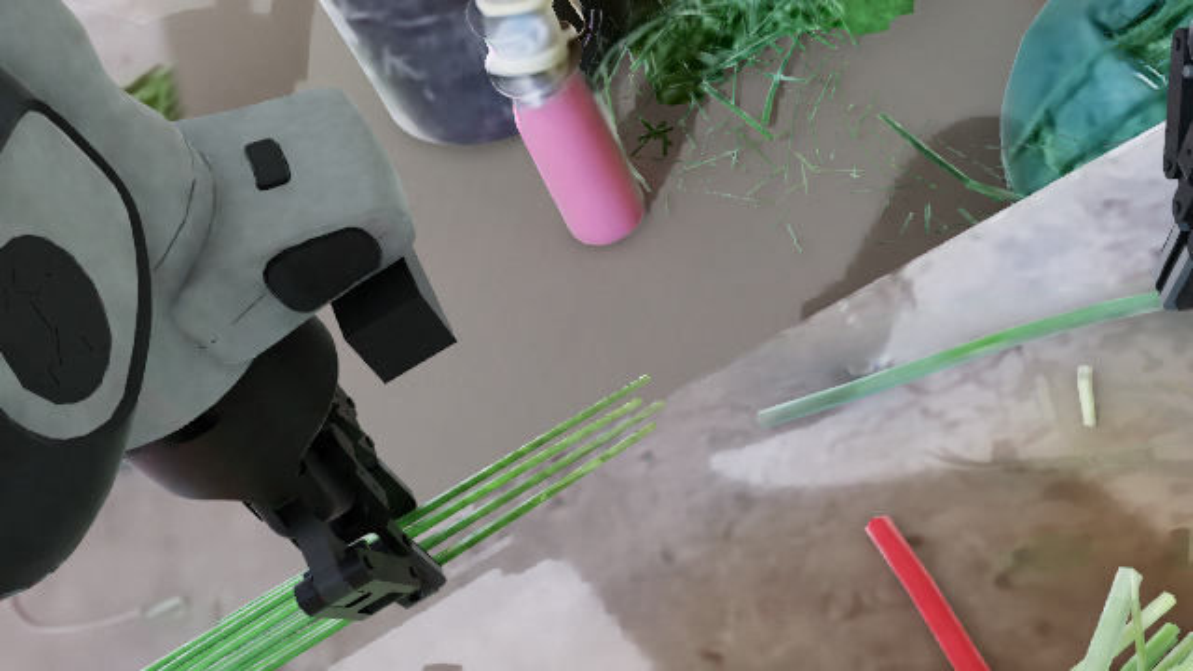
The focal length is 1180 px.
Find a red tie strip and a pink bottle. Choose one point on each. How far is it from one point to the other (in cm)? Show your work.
Red tie strip: pixel (919, 584), depth: about 46.4 cm
Pink bottle: pixel (610, 207), depth: about 101.5 cm
Gap across the image: about 23.8 cm
Depth gap = 101.5 - 46.4 = 55.1 cm
Distance = sqrt(gap across the image^2 + depth gap^2) = sqrt(23.8^2 + 55.1^2) = 60.0 cm
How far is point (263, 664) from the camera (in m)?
0.484
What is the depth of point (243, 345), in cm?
32.5
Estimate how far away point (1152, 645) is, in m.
0.381
